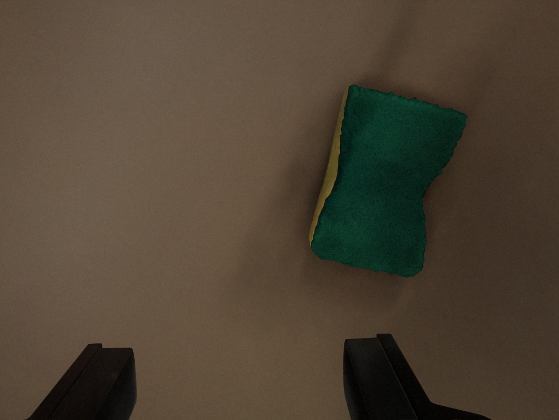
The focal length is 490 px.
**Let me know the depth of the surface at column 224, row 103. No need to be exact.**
29 centimetres

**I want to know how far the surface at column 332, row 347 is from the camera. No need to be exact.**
33 centimetres

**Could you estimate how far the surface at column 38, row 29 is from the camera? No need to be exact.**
28 centimetres

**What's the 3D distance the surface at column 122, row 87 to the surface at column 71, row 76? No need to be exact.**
3 centimetres

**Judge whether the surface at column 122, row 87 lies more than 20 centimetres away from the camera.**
yes

